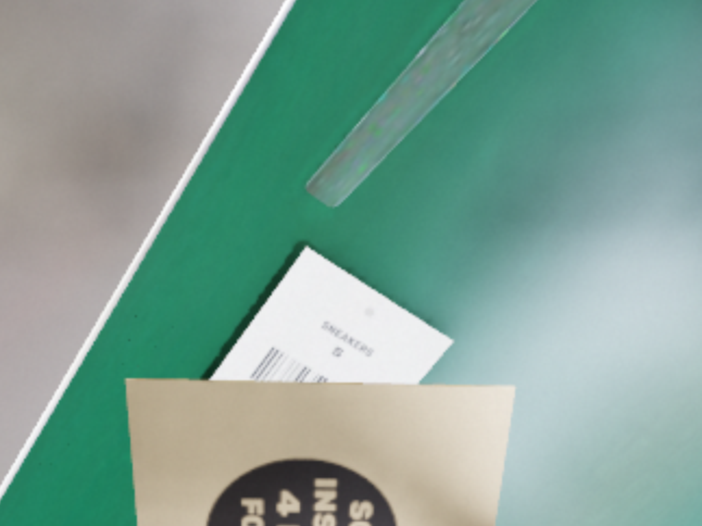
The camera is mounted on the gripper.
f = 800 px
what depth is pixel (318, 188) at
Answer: ~19.3 cm
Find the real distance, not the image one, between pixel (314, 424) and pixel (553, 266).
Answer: ~12.1 cm
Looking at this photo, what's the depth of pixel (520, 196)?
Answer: ~19.8 cm
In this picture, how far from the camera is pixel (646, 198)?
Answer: ~20.1 cm
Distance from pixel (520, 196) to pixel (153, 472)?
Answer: ~12.5 cm
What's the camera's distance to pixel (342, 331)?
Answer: ~20.5 cm
